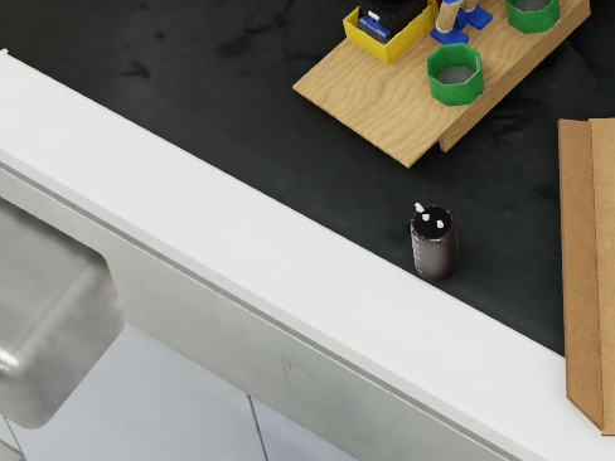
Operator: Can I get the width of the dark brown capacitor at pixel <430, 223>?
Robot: 0.03 metres
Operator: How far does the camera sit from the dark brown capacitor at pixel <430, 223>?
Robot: 1.23 metres
